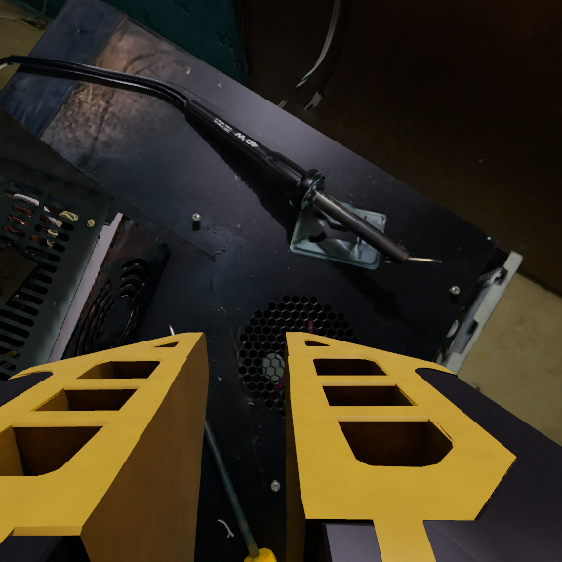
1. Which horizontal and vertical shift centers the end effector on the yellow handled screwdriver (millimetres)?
right by 4 mm, down by 194 mm
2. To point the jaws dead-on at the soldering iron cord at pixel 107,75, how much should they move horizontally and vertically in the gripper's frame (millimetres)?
left by 104 mm, up by 58 mm
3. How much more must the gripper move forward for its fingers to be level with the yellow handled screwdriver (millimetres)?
roughly 49 mm
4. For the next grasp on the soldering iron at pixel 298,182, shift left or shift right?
right
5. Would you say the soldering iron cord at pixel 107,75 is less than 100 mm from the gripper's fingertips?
no
